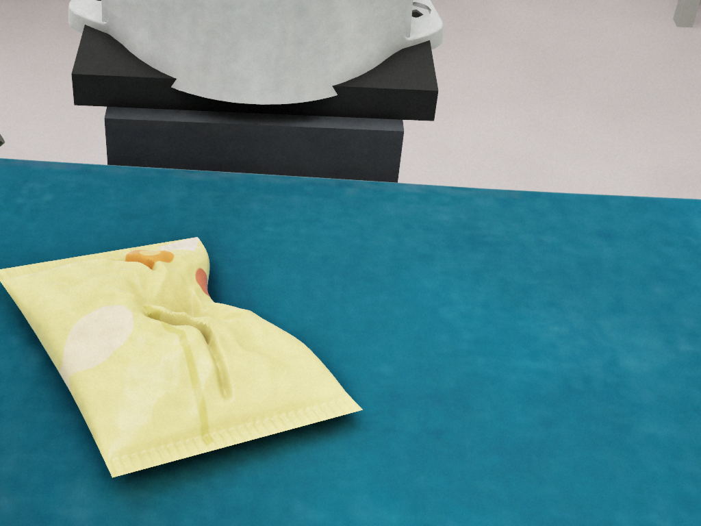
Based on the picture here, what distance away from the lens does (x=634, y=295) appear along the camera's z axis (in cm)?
47.9

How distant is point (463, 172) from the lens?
1.774 m

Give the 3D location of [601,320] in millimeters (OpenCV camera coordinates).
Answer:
(99, 23, 466)

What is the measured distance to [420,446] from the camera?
1.344 ft

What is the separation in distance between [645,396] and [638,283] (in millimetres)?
64

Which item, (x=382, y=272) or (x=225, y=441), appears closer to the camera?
(x=225, y=441)

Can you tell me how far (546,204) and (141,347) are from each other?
0.681 ft

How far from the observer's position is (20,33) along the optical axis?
6.492 ft

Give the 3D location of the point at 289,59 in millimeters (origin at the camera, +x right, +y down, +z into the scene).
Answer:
(-28, -93, 539)

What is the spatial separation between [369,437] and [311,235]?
11.2 cm

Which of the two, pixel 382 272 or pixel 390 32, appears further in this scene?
pixel 390 32

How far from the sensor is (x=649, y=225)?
1.691 feet

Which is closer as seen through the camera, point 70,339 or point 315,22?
point 70,339

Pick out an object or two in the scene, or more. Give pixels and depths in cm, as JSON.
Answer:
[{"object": "yellow snack bag", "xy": [204, 390], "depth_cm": 39.2}]

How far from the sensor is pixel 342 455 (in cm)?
40.4

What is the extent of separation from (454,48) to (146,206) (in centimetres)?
161.3

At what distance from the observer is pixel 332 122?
56.1cm

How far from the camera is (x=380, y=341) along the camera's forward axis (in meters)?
0.448
